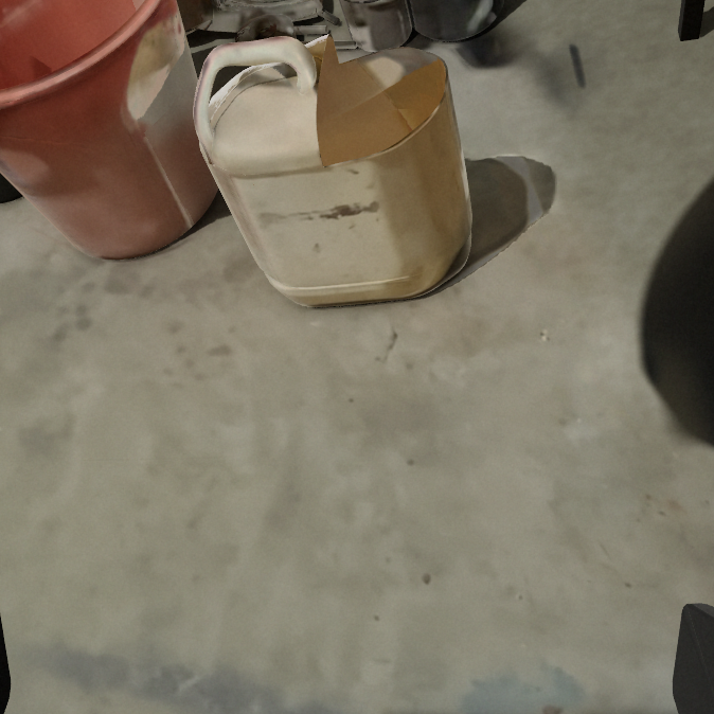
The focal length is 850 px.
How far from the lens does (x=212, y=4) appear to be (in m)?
1.207

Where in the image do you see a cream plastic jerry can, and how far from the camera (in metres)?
(361, 162), 0.746 metres

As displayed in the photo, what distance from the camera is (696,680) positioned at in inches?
4.14

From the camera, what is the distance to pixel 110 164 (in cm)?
90.0

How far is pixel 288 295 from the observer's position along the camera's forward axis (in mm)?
926

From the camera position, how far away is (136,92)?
85.8cm

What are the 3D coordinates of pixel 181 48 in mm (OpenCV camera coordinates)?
(-186, -328, 909)

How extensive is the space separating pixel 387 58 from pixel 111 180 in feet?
1.073

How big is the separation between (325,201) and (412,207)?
0.082 m

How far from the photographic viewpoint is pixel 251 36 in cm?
118.1

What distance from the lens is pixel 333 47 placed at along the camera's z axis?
31.02 inches

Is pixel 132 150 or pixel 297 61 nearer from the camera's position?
pixel 297 61

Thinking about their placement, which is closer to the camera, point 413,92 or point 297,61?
point 297,61

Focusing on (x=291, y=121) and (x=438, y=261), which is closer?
(x=291, y=121)

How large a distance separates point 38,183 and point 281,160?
322mm

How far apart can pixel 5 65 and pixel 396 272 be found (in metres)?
0.538

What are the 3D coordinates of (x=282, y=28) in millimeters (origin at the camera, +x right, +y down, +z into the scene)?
(-101, -446, 1160)

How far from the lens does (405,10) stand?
3.621 feet
